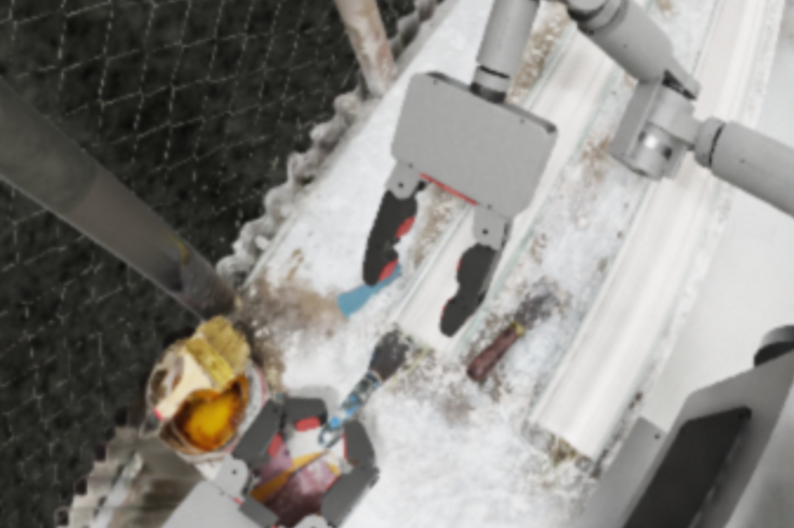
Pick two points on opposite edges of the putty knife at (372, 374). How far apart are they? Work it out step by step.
Actual size ≈ 17.5 cm
Opposite edges: (318, 438), (404, 337)
Apparent size = √((404 − 318)² + (438 − 337)²) = 133 px
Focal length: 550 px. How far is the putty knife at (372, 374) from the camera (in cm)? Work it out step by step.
Distance from the camera = focal length × actual size ÷ apparent size = 550 × 17.5 ÷ 133 = 72.4 cm
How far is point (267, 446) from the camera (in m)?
0.66
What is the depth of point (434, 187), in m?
0.88
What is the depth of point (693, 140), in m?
0.54
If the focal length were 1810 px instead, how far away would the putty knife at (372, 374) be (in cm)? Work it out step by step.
Distance from the camera = focal length × actual size ÷ apparent size = 1810 × 17.5 ÷ 133 = 238.2 cm
